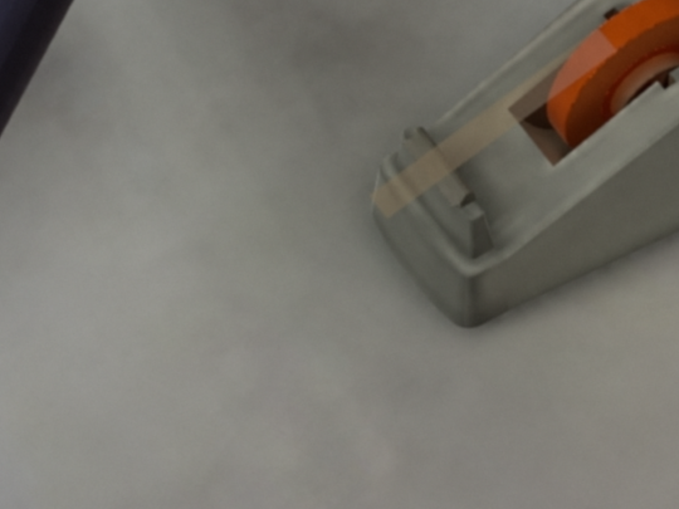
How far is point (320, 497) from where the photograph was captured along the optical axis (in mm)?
986

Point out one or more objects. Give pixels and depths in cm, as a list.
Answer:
- orange disc [663, 27]: 98.7 cm

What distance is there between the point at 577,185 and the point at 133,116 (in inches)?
5.61

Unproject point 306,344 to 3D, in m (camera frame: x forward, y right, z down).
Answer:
(1.011, -0.009, 0.026)

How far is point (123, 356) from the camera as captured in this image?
3.320 ft

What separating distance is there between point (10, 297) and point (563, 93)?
0.554 feet

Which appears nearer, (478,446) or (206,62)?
(478,446)

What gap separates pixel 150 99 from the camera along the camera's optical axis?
105.8cm

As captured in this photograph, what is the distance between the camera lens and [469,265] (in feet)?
3.259

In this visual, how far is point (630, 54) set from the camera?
98.9 cm

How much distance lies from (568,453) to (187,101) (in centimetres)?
16.2

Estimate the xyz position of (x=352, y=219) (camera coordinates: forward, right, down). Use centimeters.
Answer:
(103.3, 0.4, -1.0)

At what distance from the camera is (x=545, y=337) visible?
1.009m

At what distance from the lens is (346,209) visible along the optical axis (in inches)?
40.73

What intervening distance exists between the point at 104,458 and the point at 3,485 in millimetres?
29

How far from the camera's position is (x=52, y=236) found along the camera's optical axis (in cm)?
103.4
